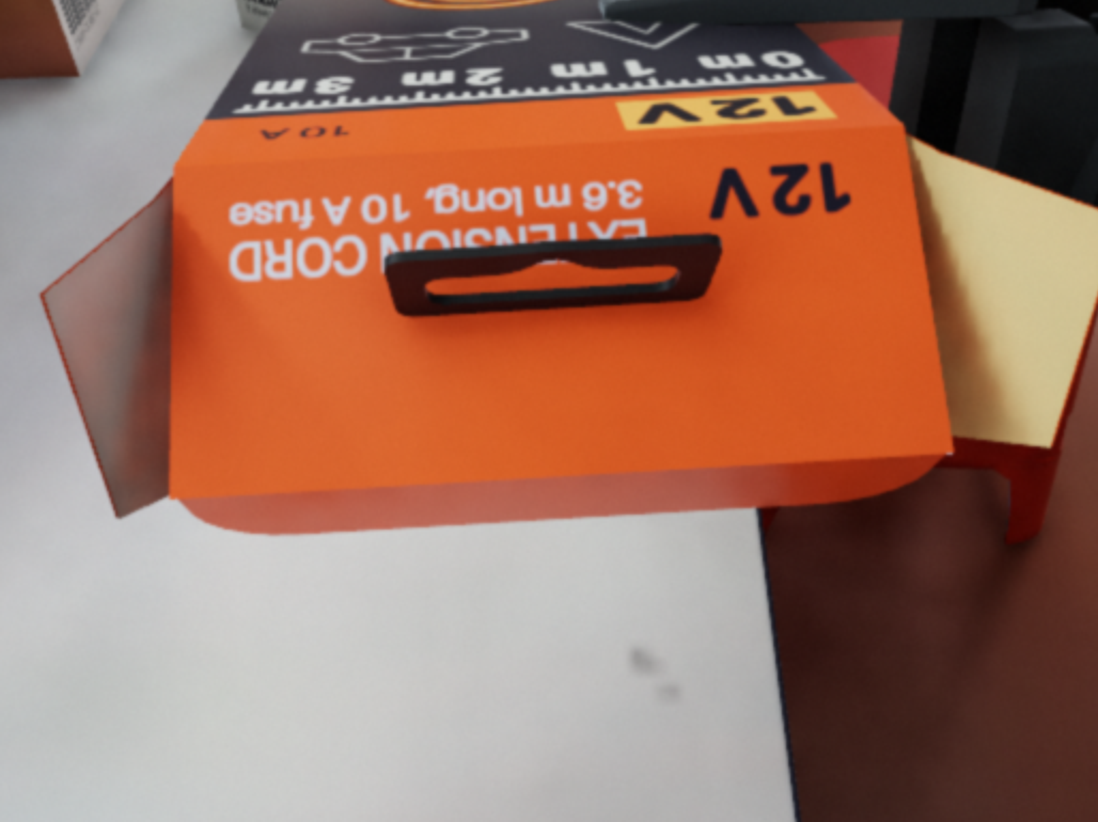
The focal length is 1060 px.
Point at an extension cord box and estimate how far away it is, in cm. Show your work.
Position in the image: (468, 349)
Edge pixels: (83, 257), (1074, 198)
Span in the image = √((1074 − 83)² + (257 − 198)²) = 993 px
True span ≈ 13.0 cm
Depth = focal length × true span / span in the image = 1060 × 13.0 / 993 = 13.9 cm
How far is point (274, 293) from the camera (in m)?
0.146
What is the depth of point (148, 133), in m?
0.477
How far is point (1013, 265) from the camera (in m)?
0.145
